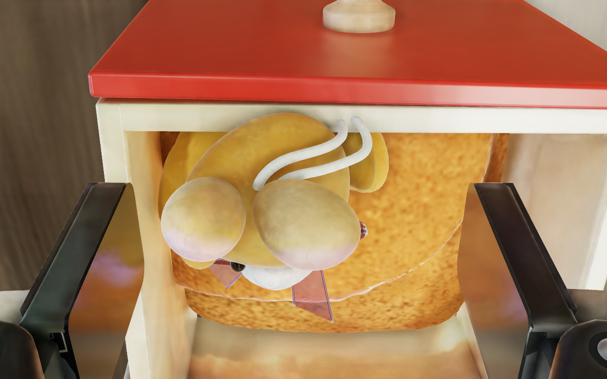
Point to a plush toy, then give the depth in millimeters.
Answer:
(213,204), 97 millimeters

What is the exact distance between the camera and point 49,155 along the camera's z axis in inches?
9.36

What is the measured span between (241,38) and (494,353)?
91 millimetres

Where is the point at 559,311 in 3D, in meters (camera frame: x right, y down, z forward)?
(0.033, 0.016, 0.086)

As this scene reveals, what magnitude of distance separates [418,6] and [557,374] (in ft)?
0.462

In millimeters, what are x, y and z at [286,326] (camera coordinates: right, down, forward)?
(-6, 48, 231)

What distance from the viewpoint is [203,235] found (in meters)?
0.093

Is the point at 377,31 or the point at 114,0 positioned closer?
the point at 377,31

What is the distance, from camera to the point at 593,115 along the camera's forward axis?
13.5 cm

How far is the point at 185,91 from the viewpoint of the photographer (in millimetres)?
129

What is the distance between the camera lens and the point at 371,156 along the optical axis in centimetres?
13.7

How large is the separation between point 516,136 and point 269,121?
103 mm

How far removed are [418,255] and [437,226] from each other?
1.0 centimetres

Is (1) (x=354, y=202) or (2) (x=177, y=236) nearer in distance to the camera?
(2) (x=177, y=236)

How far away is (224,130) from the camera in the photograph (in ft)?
0.437

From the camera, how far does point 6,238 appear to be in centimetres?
25.7

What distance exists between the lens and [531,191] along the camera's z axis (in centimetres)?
18.6

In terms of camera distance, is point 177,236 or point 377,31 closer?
point 177,236
